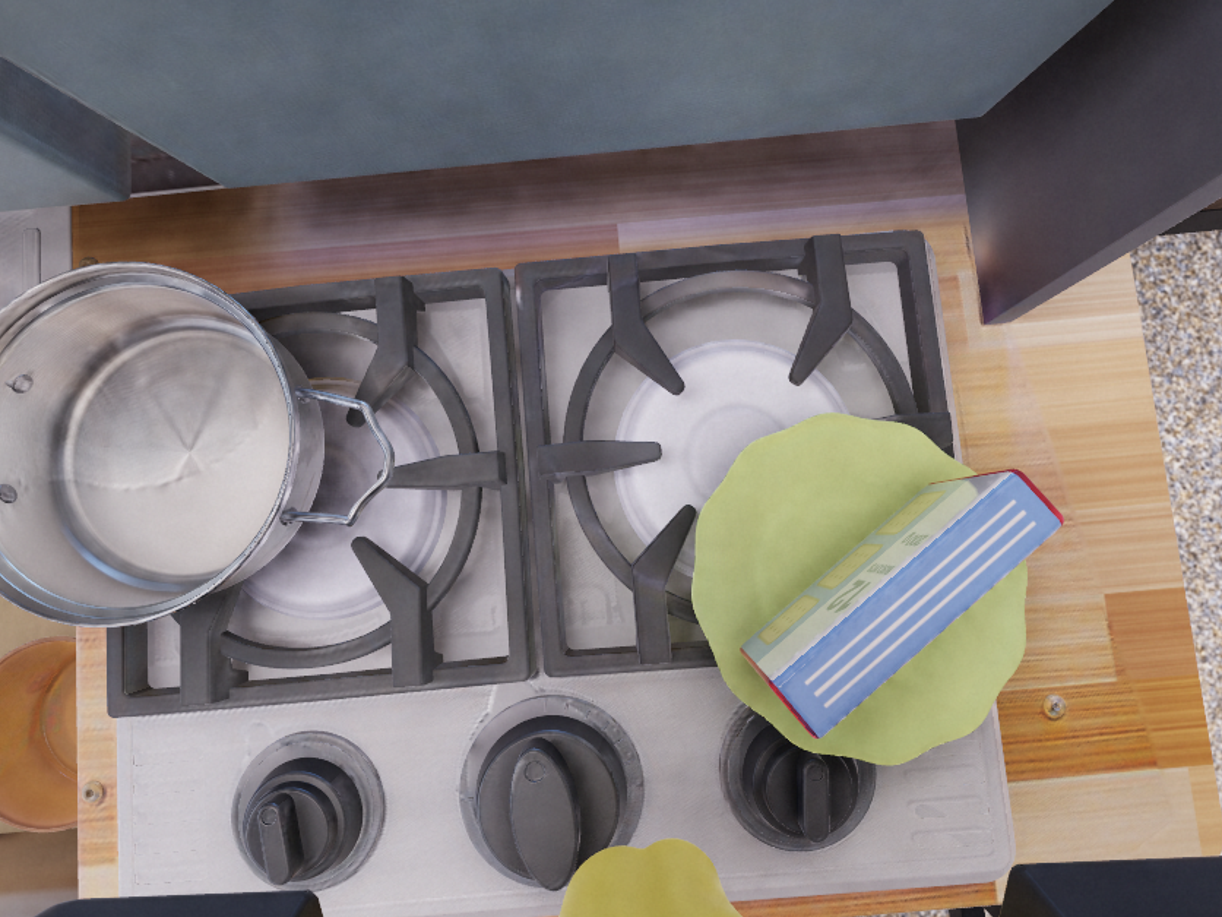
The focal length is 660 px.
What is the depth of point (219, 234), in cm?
24.6
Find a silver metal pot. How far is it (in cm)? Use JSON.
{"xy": [180, 480], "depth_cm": 20.6}
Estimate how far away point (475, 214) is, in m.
0.245
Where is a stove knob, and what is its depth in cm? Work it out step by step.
Location: (581, 802)
Opposite edges: (492, 854), (606, 740)
Size in the image = √((606 - 492)² + (854 - 740)²) = 161 px
True size ≈ 4.7 cm
Depth = focal length · true size / size in the image = 660 · 4.7 / 161 = 19.3 cm
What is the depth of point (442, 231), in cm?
24.4
